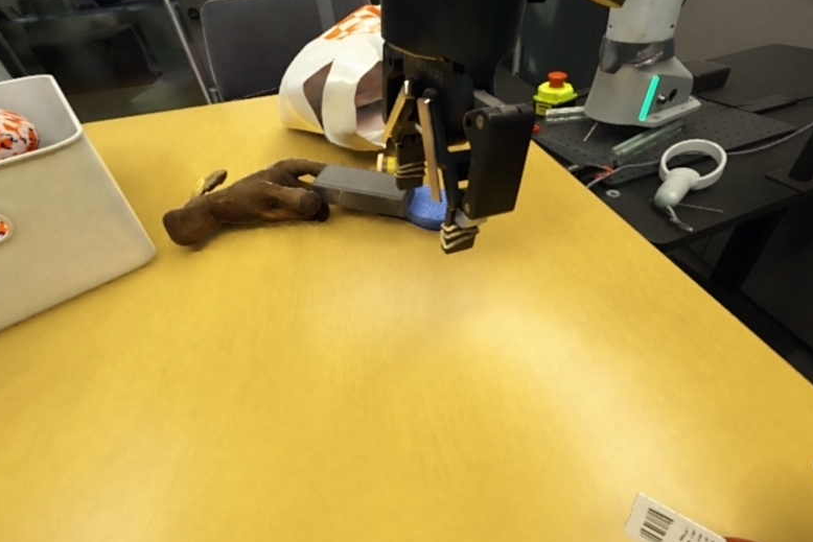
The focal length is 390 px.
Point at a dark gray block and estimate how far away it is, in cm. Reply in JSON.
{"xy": [357, 188], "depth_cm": 48.4}
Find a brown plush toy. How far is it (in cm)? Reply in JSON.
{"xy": [276, 203], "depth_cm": 51.2}
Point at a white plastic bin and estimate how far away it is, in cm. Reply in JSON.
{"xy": [90, 243], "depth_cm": 42.4}
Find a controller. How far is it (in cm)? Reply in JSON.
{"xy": [676, 188], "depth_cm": 60.5}
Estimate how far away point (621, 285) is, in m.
0.394
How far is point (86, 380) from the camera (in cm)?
35.3
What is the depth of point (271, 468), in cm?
28.2
